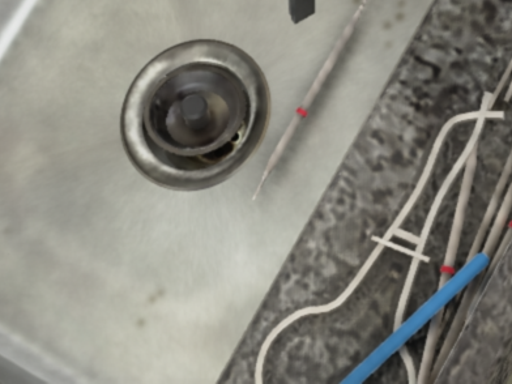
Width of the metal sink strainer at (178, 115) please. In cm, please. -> Looks like 6.4 centimeters.
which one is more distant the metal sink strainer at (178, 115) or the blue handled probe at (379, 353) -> The metal sink strainer is the more distant one.
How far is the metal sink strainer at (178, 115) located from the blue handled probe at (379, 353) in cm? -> They're about 28.3 centimeters apart.
